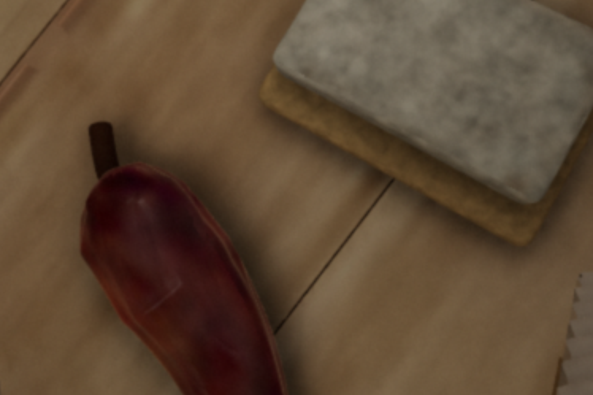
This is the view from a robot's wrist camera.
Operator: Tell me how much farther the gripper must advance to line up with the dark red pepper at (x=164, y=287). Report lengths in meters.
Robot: Counting only the direction the gripper points, the dark red pepper at (x=164, y=287) is ahead of the jaw tips by 0.103m.
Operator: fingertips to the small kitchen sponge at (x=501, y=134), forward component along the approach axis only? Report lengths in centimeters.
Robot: The approach depth from the fingertips to the small kitchen sponge at (x=501, y=134) is about 11.8cm.
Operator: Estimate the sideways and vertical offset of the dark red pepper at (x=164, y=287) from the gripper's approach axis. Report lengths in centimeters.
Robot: The sideways and vertical offset from the gripper's axis to the dark red pepper at (x=164, y=287) is 3.4cm left and 5.3cm down.
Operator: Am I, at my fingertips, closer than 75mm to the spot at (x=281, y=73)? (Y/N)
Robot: N
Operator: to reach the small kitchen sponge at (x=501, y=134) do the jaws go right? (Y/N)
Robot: Y
